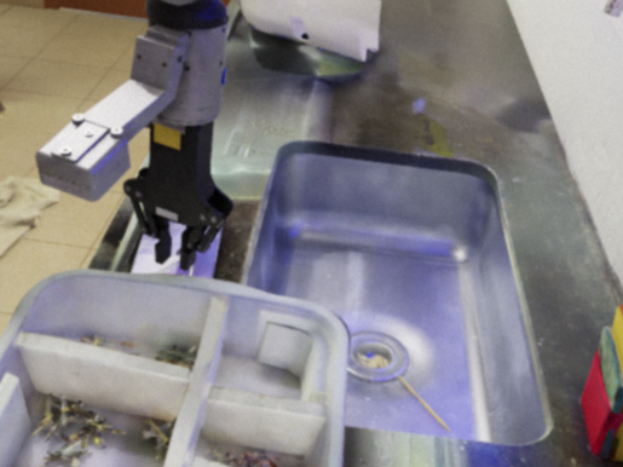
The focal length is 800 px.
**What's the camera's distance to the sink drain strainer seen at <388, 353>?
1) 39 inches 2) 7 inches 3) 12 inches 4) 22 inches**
1

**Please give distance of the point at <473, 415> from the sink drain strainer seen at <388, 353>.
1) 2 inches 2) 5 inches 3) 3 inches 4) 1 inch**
2

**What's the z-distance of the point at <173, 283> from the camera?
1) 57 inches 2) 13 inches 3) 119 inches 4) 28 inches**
4

